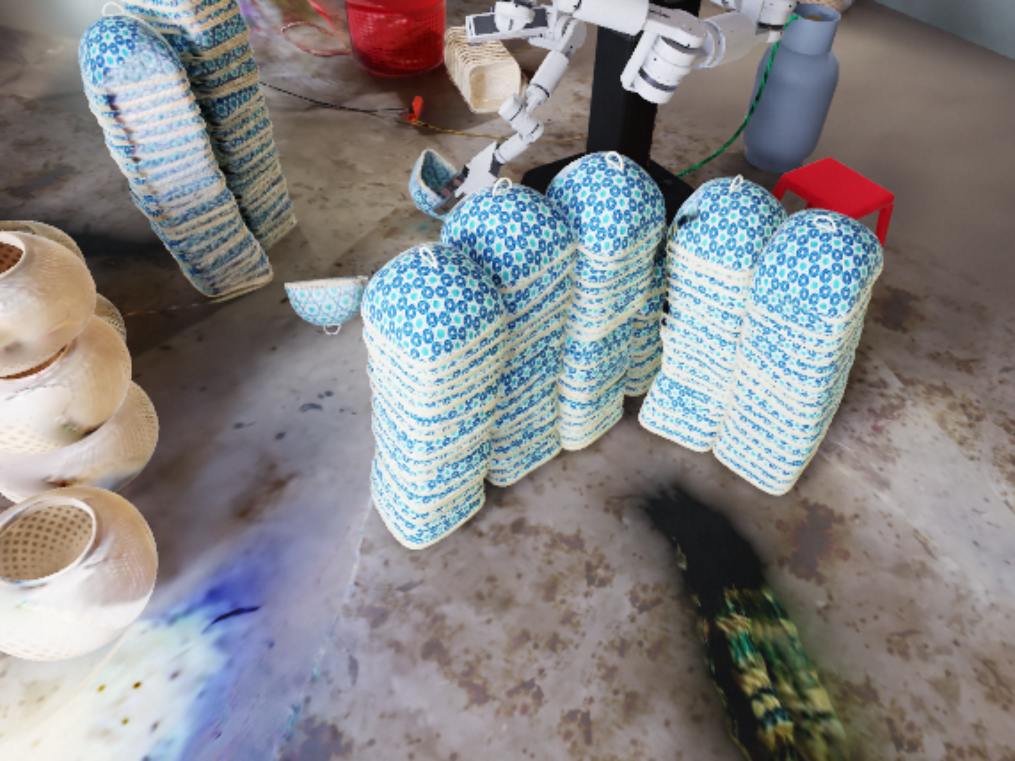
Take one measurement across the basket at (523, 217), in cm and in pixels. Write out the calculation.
True size ≈ 20.8 cm
Opposite edges: (465, 195), (549, 266)
Apparent size = √((549 - 465)² + (266 - 195)²) = 110 px
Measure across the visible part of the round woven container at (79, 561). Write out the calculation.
True size ≈ 33.1 cm
Opposite edges: (79, 485), (79, 656)
Apparent size = 656 - 485 = 171 px
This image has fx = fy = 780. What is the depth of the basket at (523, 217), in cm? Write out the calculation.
Depth = focal length · true size / apparent size = 780 · 20.8 / 110 = 147.5 cm
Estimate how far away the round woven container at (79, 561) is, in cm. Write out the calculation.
Depth = focal length · true size / apparent size = 780 · 33.1 / 171 = 151.0 cm
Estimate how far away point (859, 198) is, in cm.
250.1
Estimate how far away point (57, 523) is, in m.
1.680
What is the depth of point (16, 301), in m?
1.430
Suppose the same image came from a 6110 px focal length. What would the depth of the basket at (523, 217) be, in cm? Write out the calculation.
Depth = focal length · true size / apparent size = 6110 · 20.8 / 110 = 1155.3 cm
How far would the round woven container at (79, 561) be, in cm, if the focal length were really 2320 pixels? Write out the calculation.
Depth = focal length · true size / apparent size = 2320 · 33.1 / 171 = 449.1 cm
